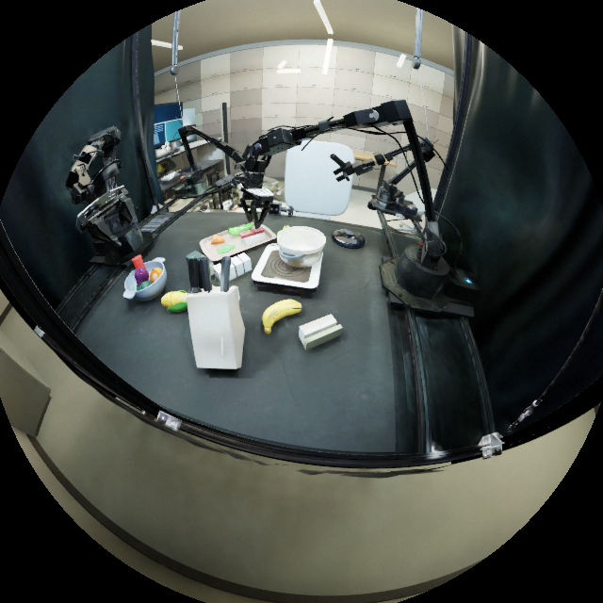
Straight-line distance, the round container located at (294,238) to the spot at pixel (311,397): 39.3 cm.
Given the dark round kitchenware located at (350,239) and the white kitchen appliance located at (272,267), the farther one from the lens is the dark round kitchenware.
Straight-line distance, the spot at pixel (207,350) to the spot at pixel (285,250): 27.1 cm.
